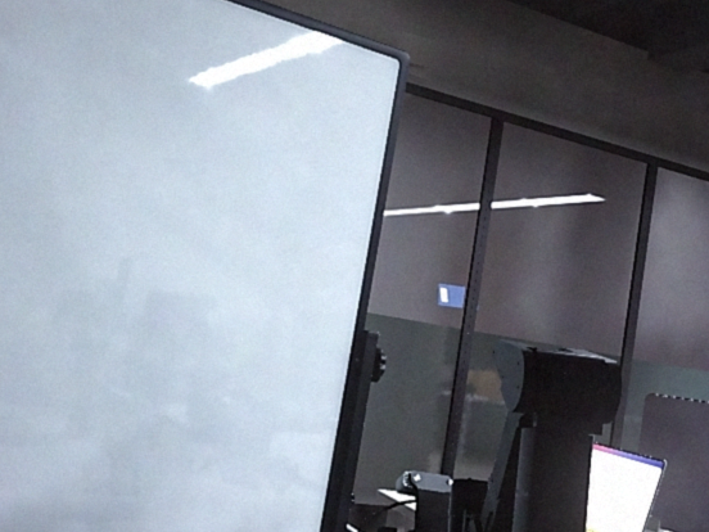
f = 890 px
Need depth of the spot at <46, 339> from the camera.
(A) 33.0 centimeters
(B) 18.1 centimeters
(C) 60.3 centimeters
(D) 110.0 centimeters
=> D
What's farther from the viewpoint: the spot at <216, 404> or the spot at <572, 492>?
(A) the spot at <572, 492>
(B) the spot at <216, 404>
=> B
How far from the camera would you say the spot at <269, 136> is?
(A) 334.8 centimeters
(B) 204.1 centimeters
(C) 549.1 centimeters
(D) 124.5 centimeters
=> D
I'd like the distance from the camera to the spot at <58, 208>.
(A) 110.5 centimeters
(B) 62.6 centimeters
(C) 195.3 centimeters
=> A
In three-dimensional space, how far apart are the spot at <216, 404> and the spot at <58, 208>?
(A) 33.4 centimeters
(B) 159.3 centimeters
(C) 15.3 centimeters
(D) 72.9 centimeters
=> A
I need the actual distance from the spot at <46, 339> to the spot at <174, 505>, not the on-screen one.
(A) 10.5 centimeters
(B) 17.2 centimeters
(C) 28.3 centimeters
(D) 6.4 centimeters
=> C
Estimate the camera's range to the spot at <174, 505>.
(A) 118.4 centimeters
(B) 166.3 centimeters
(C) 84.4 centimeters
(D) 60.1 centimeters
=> A
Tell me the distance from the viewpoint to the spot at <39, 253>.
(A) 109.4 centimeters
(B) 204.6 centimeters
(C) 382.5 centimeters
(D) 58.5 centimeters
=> A
